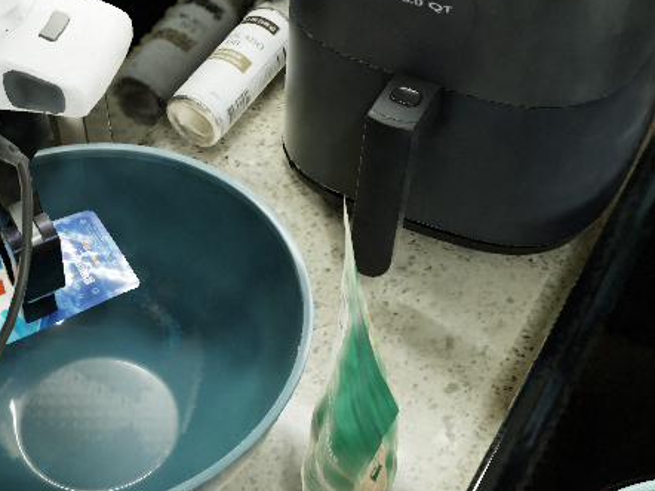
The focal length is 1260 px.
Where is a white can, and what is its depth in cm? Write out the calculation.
Location: (240, 60)
Opposite edges: (219, 44), (266, 85)
Span in pixels = √((266 - 219)² + (85 - 44)²) = 62 px
Real span ≈ 5.2 cm
Depth = focal length · real span / span in pixels = 1260 · 5.2 / 62 = 105.7 cm
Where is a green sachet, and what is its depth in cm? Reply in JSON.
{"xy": [338, 444], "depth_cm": 69.5}
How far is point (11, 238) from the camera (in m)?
0.673
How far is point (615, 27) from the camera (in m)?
0.780
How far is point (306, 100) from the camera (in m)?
0.930
